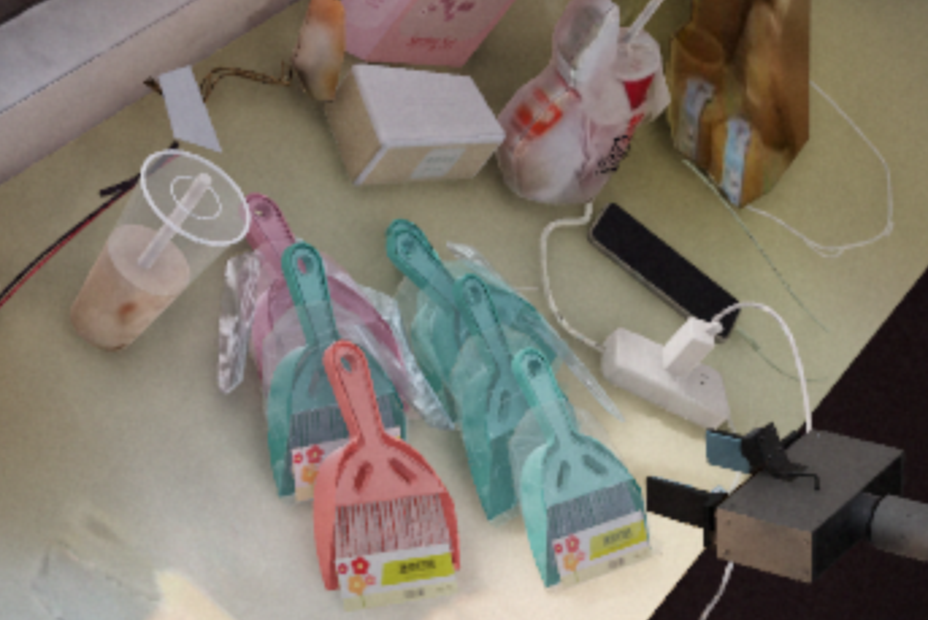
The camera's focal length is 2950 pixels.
Looking at the coral red dustpan at pixel x=320, y=496 and the brown bag at pixel x=731, y=39, the camera sits closer to the coral red dustpan.
The width across the paper label card at pixel x=409, y=575 works out to 0.04m.
The paper label card at pixel x=409, y=575 appears at a camera distance of 2.26m.
